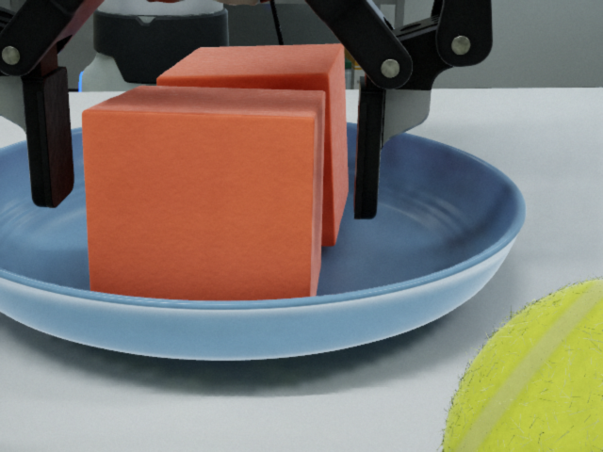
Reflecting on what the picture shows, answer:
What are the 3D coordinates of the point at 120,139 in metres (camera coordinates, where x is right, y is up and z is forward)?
(-0.048, 0.023, 0.231)

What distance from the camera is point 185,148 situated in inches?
9.08

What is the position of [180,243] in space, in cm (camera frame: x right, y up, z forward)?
(-3.3, -0.5, 23.8)

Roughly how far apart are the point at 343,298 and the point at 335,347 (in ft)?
0.064

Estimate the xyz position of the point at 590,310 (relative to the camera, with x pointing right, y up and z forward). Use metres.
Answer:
(0.045, -0.013, 0.135)

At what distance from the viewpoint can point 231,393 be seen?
9.13 inches

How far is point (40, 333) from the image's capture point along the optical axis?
26.1 cm

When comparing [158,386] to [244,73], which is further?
[244,73]

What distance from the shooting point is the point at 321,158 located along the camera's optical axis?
27.4cm

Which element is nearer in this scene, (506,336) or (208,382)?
(506,336)

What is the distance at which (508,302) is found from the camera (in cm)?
28.8

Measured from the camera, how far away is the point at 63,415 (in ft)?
0.722

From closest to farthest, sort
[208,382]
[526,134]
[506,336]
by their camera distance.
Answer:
[506,336] < [208,382] < [526,134]

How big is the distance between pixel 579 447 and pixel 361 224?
0.225 m

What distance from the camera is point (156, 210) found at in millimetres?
236

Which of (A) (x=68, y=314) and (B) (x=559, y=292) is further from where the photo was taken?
(A) (x=68, y=314)

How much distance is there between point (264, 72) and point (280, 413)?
125 millimetres

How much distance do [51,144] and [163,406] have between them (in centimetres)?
8.1

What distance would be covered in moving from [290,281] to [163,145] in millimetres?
50

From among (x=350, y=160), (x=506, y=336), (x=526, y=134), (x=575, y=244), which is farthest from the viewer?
(x=526, y=134)

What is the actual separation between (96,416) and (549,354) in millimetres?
128

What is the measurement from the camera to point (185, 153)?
0.231 metres

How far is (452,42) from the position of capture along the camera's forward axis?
226mm
